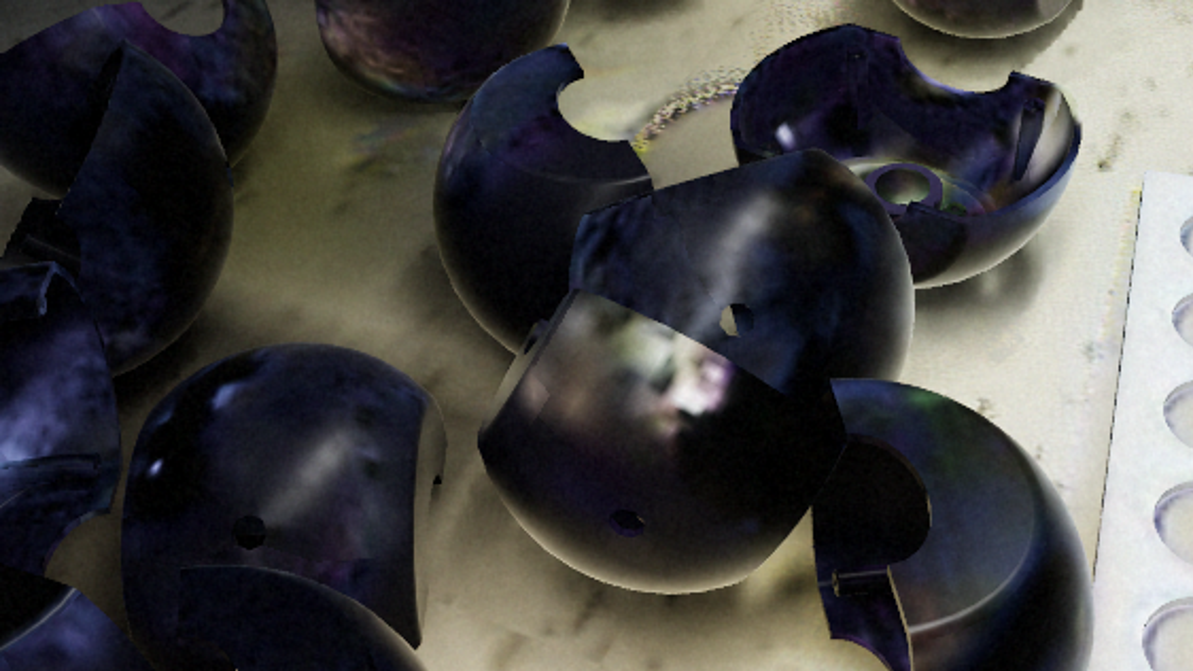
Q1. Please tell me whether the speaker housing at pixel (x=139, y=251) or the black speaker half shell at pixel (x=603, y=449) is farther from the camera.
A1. The speaker housing.

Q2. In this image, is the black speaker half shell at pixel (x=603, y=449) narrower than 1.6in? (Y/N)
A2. N.

